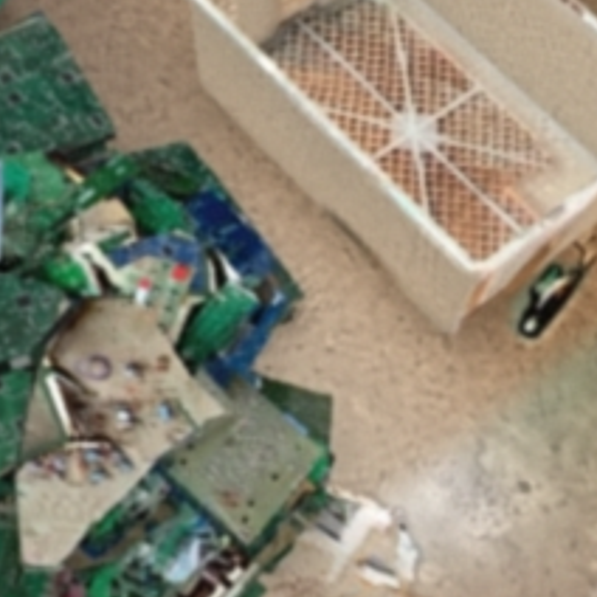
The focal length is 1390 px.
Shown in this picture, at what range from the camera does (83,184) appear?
4.510 feet

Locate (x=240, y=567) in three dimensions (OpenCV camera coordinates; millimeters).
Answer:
(-45, 217, 1157)

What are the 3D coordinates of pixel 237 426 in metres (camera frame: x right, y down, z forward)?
(-0.051, 0.110, 1.231)

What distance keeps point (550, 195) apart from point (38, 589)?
0.749 meters

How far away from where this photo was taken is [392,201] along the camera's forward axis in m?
1.363

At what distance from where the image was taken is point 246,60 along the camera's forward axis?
1466 millimetres

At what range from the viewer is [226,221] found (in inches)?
57.84

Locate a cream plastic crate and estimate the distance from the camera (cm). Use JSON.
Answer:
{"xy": [390, 88], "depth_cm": 162.9}

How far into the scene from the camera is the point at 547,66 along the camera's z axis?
5.186 ft

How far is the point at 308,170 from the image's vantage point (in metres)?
1.511

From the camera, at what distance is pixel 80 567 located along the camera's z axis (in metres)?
1.211

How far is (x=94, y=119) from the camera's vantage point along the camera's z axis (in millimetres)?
1487
